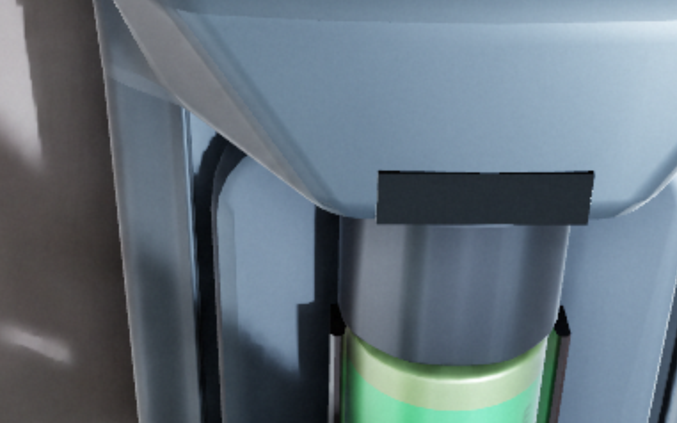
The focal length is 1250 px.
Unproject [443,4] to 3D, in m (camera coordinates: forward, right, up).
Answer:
(0.065, 0.005, 0.011)

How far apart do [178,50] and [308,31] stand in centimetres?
1.0

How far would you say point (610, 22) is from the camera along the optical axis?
66 mm

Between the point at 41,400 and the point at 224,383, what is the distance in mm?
30

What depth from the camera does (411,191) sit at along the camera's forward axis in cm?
7.0

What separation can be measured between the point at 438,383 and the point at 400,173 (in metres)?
0.02

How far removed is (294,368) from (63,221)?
26mm

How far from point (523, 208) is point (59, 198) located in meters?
0.05

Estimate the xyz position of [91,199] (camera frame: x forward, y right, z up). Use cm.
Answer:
(10.5, -2.1, 0.1)

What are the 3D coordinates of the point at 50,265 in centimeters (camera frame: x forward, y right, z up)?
(10.8, -2.5, -0.5)

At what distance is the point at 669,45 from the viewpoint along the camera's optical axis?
67 mm

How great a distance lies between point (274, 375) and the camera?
0.09m

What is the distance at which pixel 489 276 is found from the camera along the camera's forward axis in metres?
0.08

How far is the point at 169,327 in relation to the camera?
0.315 ft

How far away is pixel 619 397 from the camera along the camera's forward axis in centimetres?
9.5

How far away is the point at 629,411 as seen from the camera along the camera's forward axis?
96mm

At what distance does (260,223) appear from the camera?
8.6 cm
